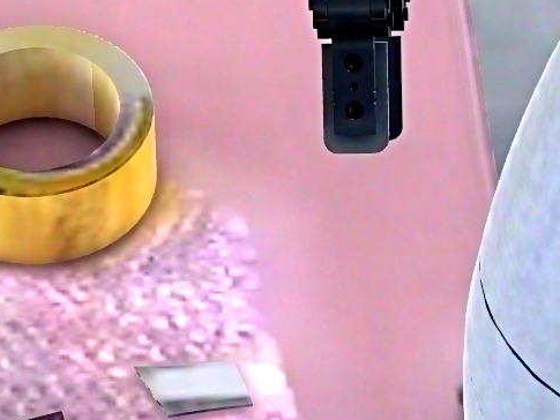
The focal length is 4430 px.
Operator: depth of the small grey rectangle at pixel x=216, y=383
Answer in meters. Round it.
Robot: 1.9
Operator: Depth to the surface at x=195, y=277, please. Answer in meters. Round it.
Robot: 2.0
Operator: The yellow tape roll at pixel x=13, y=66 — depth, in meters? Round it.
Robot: 2.0
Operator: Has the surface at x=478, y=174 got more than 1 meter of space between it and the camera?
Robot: yes
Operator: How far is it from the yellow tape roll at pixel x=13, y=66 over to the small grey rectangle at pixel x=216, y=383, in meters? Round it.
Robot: 0.2
